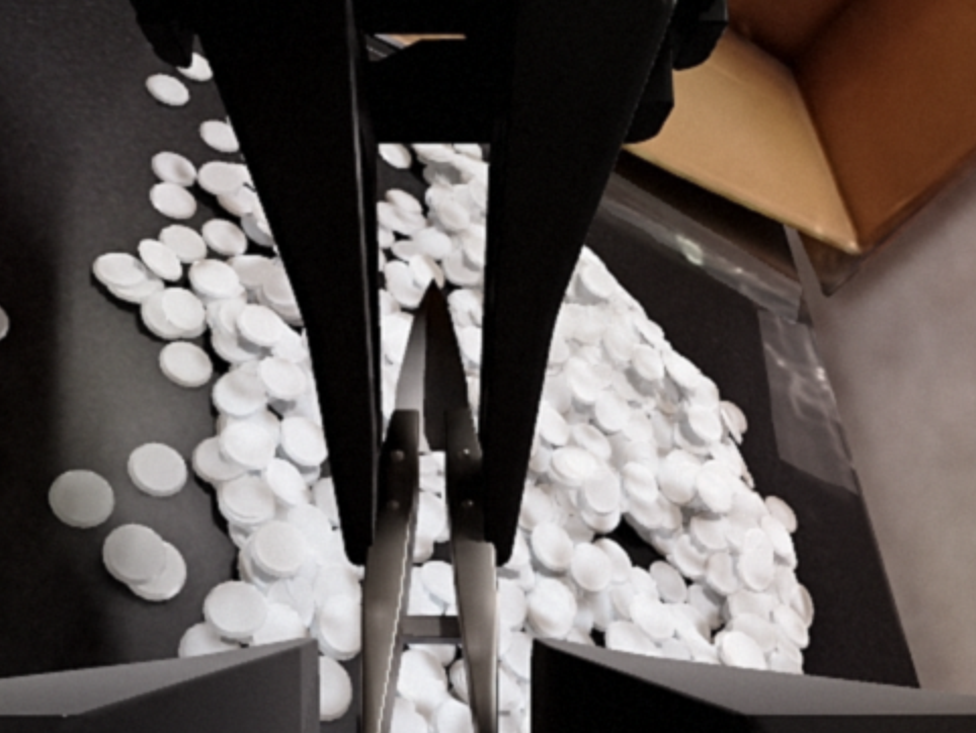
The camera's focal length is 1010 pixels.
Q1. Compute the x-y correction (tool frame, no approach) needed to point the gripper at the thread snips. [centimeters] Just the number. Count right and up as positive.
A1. [-0.2, 2.7]

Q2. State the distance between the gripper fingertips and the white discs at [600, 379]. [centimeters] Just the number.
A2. 24.7

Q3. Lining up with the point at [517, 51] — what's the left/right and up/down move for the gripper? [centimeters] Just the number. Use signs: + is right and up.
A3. [1.1, 7.6]

